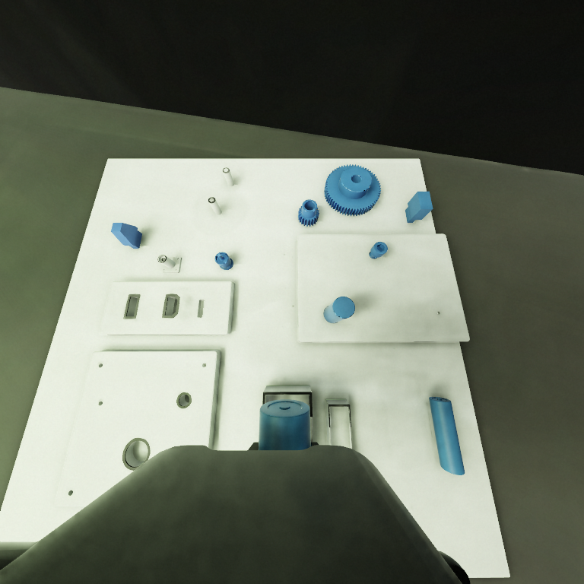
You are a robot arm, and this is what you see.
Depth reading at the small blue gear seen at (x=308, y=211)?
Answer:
18.9 cm
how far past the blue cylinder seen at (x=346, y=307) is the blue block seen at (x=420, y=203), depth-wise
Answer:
5.1 cm
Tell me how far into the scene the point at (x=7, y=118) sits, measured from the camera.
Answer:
25.5 cm
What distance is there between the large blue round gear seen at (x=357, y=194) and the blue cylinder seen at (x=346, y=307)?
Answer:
13.4 cm
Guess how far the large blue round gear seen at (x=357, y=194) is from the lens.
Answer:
19.8 cm
